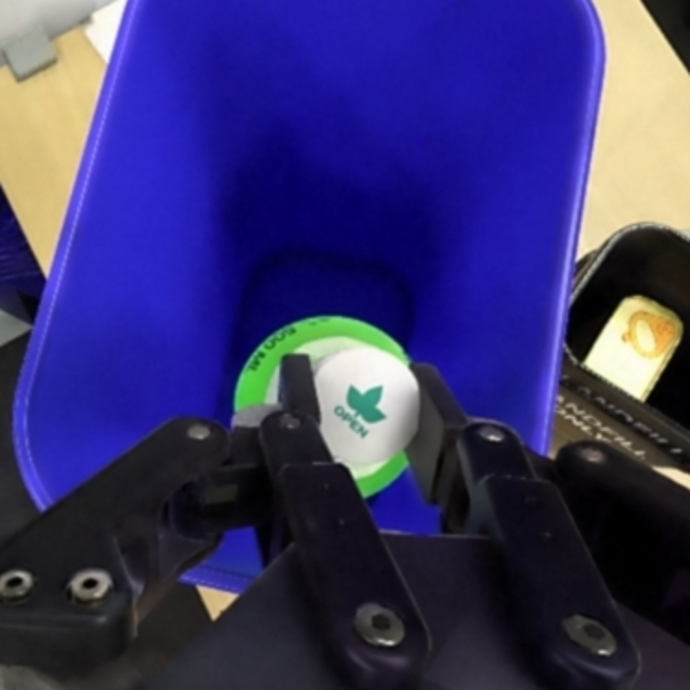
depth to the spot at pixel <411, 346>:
533 millimetres
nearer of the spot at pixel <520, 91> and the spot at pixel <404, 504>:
the spot at pixel <520, 91>
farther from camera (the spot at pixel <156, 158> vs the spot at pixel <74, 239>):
the spot at pixel <156, 158>
